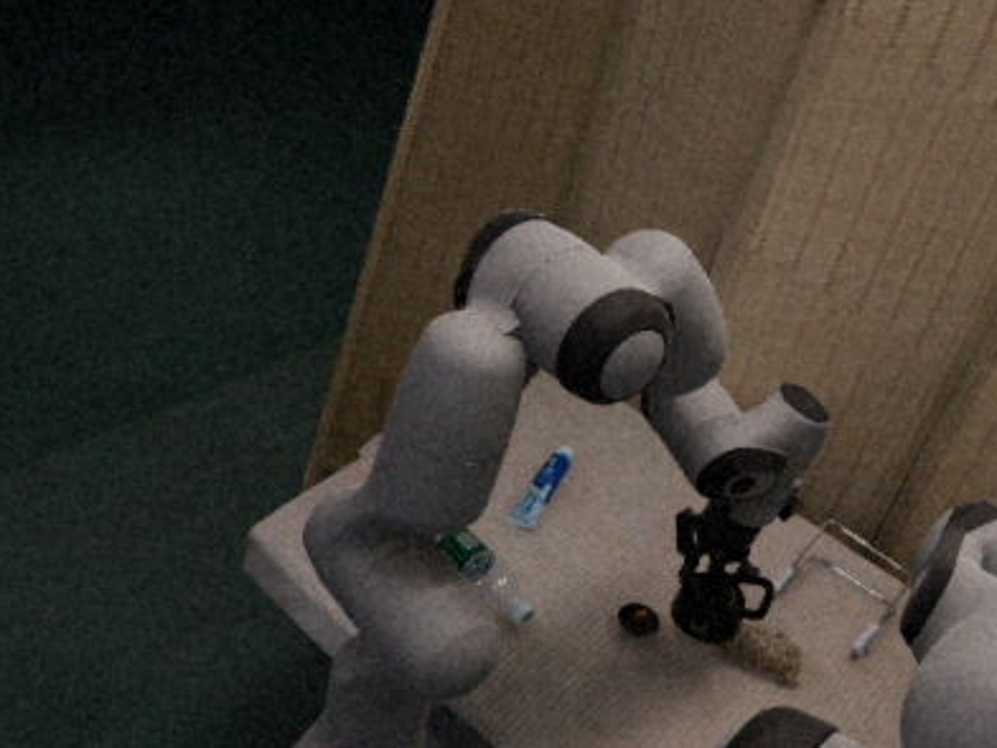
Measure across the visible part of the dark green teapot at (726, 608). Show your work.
Real size ~ 12.8 cm
Opposite edges: (671, 606), (767, 610)
Apparent size = sqrt((767 - 671)**2 + (610 - 606)**2) = 96 px
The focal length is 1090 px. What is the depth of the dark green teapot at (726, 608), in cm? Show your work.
Depth = focal length * real size / apparent size = 1090 * 12.8 / 96 = 145.3 cm
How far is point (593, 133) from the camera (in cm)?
203.0
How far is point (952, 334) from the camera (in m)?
1.767
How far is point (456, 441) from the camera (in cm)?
91.7
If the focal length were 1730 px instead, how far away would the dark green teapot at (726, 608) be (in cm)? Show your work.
Depth = focal length * real size / apparent size = 1730 * 12.8 / 96 = 230.7 cm
